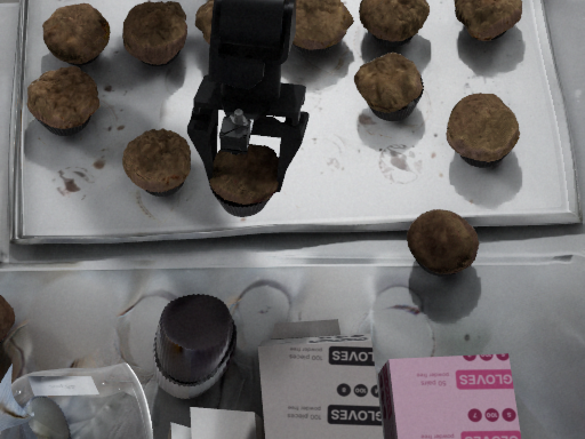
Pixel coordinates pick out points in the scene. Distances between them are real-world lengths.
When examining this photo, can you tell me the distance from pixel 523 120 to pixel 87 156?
1.601 ft

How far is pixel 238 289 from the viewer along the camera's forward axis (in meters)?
1.574

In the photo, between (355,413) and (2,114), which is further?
(2,114)

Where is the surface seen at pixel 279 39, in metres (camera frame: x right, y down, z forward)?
(-0.012, -0.167, 1.385)

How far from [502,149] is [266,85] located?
0.314 metres

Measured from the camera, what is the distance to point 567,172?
5.358 ft

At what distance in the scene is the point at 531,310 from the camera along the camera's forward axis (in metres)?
1.557

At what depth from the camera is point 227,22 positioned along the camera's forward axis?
54.40 inches

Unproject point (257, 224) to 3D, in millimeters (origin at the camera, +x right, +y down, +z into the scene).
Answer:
(-38, 6, 1609)

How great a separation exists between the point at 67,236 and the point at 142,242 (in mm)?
80

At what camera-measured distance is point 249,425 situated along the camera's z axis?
4.681ft

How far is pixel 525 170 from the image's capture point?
1.636 meters

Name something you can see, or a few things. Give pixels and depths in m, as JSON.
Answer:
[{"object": "brown muffin", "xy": [155, 175], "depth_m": 1.586}]

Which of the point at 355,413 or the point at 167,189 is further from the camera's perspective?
the point at 167,189

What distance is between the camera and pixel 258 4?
4.521ft

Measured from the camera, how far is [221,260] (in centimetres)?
159.2

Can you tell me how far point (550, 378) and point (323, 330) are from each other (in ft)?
0.773

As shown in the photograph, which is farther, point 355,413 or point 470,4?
point 470,4
